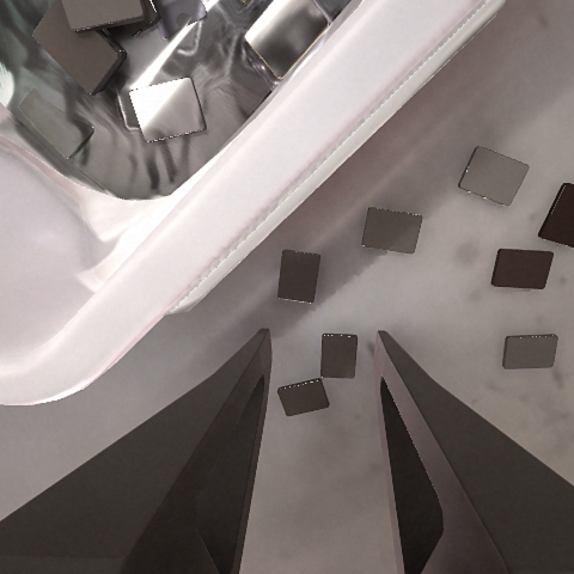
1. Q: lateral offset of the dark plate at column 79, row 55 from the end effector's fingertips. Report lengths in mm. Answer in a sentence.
The sideways correction needed to align the end effector with the dark plate at column 79, row 55 is 63 mm to the left.
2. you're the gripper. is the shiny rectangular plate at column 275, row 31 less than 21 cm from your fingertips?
Yes
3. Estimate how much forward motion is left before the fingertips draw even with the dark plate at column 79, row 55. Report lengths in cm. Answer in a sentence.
The forward distance from the fingertips along the gripper's pointing direction to the dark plate at column 79, row 55 is 2.0 cm.
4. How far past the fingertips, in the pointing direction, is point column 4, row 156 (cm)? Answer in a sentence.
The gripper's remaining advance to be level with point column 4, row 156 is 1.8 cm.
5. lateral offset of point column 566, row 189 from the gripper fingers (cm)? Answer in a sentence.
Relative to the jaws, the side-to-side position of point column 566, row 189 is 7.8 cm to the right.
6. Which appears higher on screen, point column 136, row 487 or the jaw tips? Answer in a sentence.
In the picture, the jaw tips appear higher than point column 136, row 487.
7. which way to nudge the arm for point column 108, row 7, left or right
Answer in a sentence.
With the gripper as reference, point column 108, row 7 sits to the left.
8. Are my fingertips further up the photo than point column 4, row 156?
No.
